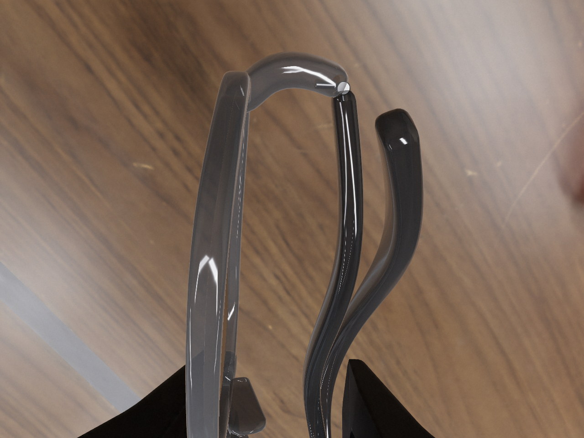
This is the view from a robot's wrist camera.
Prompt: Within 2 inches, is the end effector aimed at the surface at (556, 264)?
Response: No.

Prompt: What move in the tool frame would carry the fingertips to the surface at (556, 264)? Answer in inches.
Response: Right by 4.8 inches, down by 1.6 inches, forward by 5.2 inches.

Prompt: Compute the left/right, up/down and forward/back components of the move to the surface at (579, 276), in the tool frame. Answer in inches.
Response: Right by 5.3 inches, down by 1.9 inches, forward by 5.2 inches.

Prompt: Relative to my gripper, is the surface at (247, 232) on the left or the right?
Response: Left.

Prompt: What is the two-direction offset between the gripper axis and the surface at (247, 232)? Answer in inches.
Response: Left by 0.9 inches, down by 1.1 inches.

